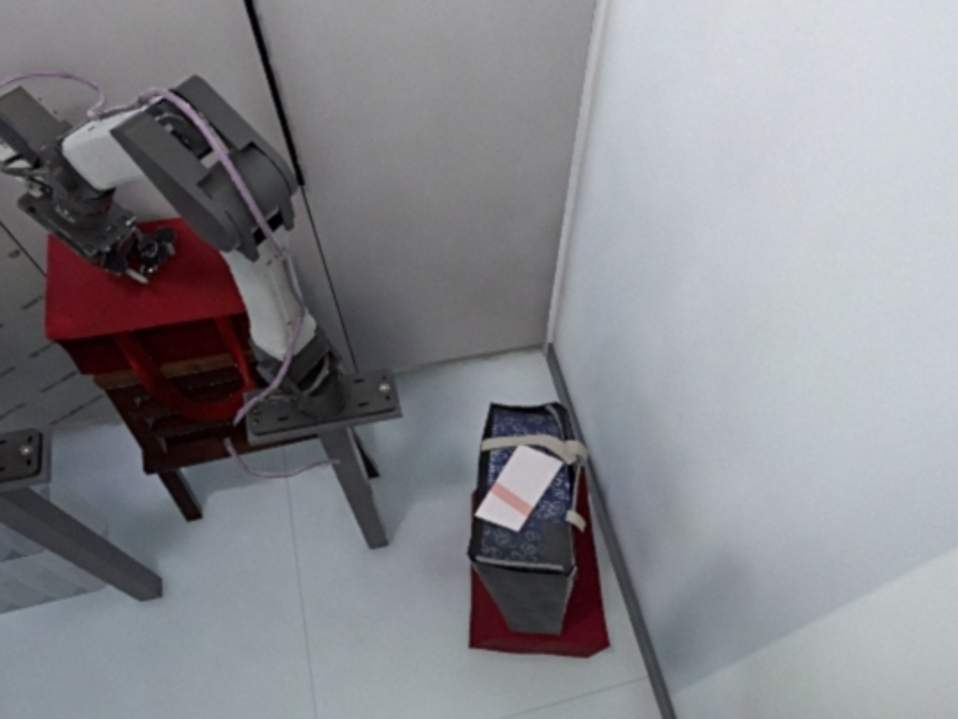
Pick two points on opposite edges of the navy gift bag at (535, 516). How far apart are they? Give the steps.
Physical size ~ 17.8 cm
Endpoints: (476, 509), (585, 522)
Size in pixels = sqrt((585 - 476)**2 + (522 - 509)**2) = 110 px
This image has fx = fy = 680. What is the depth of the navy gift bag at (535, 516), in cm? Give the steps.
Depth = focal length * physical size / size in pixels = 680 * 17.8 / 110 = 110.0 cm
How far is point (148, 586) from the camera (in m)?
1.327
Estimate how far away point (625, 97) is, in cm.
97.0
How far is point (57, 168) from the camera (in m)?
0.708
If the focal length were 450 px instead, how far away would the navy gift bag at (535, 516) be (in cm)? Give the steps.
Depth = focal length * physical size / size in pixels = 450 * 17.8 / 110 = 72.8 cm
